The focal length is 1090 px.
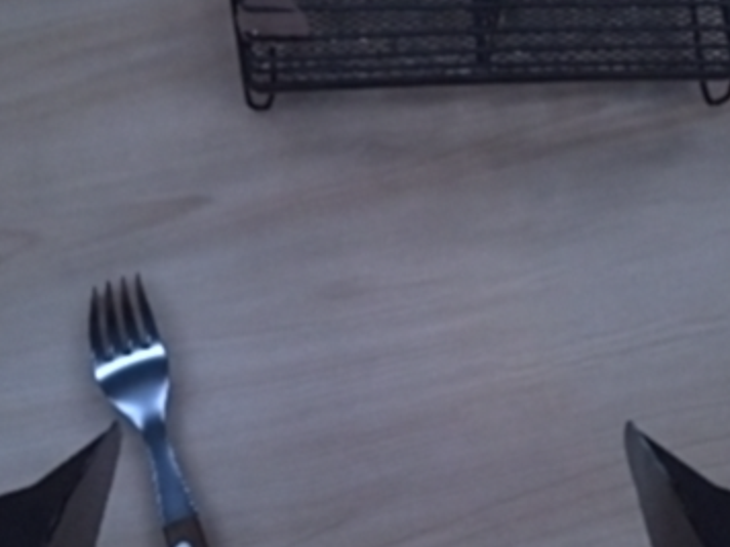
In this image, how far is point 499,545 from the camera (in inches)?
15.75

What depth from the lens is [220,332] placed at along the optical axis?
1.420ft

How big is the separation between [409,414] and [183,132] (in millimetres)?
157

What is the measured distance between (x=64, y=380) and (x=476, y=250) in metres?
0.173

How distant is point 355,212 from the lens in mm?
456

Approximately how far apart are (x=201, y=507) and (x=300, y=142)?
0.528 feet

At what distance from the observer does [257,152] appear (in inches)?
18.38

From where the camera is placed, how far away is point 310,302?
0.439 m

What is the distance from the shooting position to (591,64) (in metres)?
0.436

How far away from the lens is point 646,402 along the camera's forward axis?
0.424 meters

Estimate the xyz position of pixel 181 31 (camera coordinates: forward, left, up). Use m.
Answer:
(0.491, 0.082, 0.108)

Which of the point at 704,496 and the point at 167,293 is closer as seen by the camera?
the point at 704,496

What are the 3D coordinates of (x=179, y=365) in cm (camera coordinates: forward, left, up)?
(42.7, 7.3, -3.6)

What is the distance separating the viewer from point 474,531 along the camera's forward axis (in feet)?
1.319

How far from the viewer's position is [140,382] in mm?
404

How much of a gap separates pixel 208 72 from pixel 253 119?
32 mm

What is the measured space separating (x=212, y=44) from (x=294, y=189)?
0.269 ft

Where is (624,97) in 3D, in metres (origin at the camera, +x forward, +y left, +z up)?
(0.482, -0.114, 0.077)

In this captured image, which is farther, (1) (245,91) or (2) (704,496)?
(1) (245,91)

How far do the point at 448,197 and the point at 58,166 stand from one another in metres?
0.165
